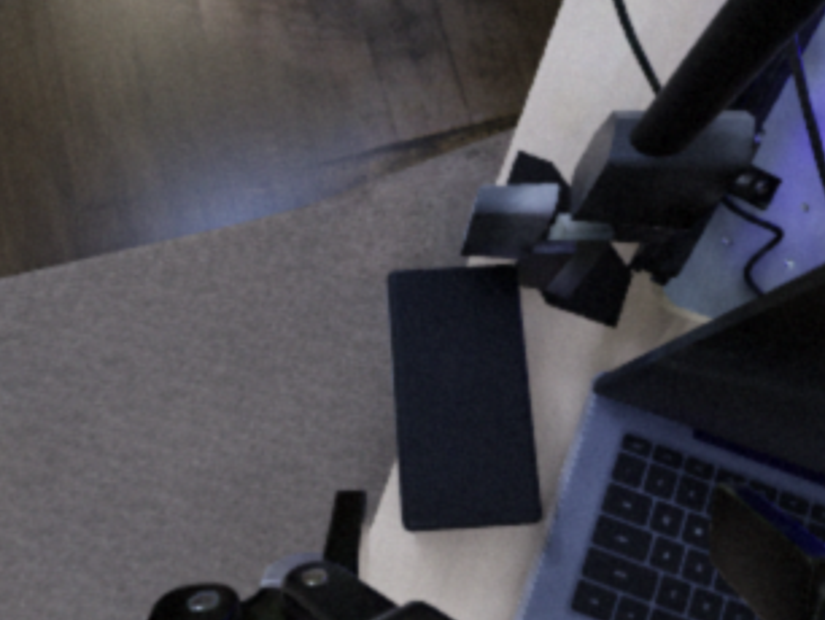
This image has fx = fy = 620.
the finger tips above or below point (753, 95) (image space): below
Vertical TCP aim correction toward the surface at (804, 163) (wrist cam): up
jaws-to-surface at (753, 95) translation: 7 in right, 6 in up and 10 in forward
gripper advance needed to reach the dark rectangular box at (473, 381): 7 in
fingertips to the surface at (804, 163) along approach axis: 11 in
